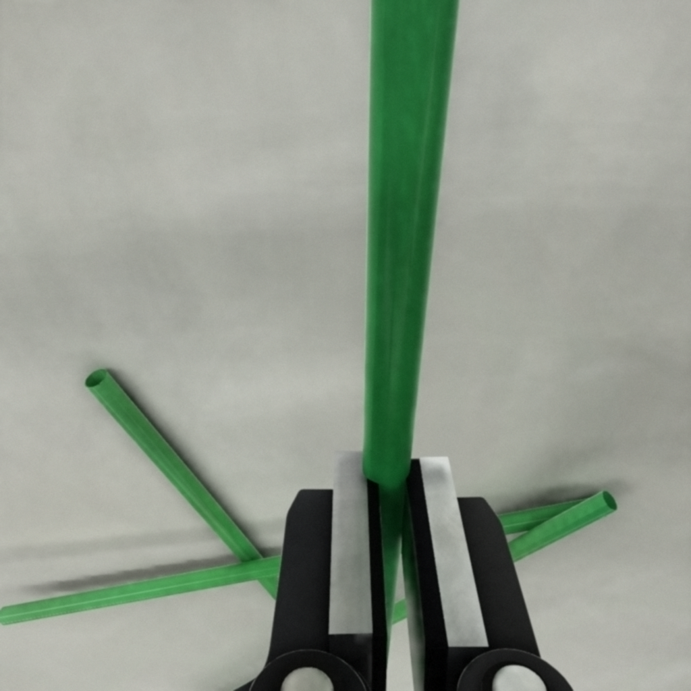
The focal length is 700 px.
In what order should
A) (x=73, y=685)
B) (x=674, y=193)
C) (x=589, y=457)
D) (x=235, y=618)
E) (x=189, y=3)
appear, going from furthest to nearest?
(x=73, y=685), (x=235, y=618), (x=589, y=457), (x=674, y=193), (x=189, y=3)

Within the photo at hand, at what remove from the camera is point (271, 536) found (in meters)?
0.270

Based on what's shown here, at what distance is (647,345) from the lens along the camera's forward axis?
197 millimetres

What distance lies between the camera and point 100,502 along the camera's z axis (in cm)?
25.5

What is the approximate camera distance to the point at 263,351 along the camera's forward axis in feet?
0.656

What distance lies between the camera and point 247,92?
0.481ft

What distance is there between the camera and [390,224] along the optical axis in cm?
6.9

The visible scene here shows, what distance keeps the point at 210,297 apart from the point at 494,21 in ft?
0.317

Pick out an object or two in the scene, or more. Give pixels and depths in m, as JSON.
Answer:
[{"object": "green stick", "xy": [523, 546], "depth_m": 0.244}, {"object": "green straw", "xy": [416, 71], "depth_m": 0.057}]

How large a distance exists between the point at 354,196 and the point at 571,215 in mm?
53

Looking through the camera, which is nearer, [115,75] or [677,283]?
[115,75]

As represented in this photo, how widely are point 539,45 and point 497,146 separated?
2.3 centimetres

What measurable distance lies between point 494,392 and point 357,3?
119 mm

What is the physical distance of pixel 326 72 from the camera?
0.144 meters

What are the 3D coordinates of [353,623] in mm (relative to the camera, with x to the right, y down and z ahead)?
(1, 32, 80)

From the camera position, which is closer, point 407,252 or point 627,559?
point 407,252

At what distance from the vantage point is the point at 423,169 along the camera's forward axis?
6.4 cm

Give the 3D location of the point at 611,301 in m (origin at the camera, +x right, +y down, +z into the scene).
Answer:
(0.071, -0.012, 0.186)
